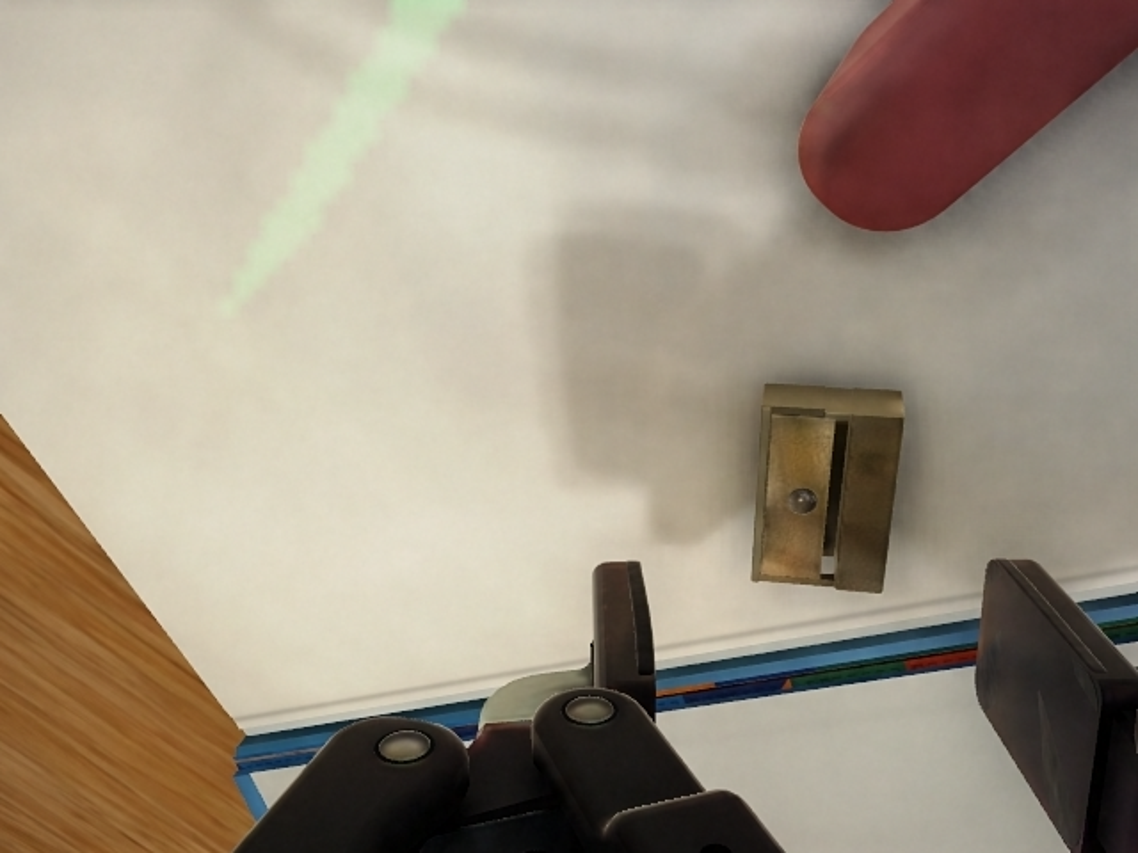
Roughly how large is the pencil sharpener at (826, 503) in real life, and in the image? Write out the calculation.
Actual size: about 3.1 cm
Edges: (821, 586), (834, 387)
Size in the image = sqrt((834 - 821)^2 + (586 - 387)^2) = 199 px
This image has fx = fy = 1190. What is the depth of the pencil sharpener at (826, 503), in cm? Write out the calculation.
Distance = focal length * actual size / size in the image = 1190 * 3.1 / 199 = 18.5 cm
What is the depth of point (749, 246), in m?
0.162
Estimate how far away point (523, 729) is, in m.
0.127
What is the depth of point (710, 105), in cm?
15.2
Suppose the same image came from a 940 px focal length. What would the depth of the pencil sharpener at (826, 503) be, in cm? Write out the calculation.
Distance = focal length * actual size / size in the image = 940 * 3.1 / 199 = 14.6 cm
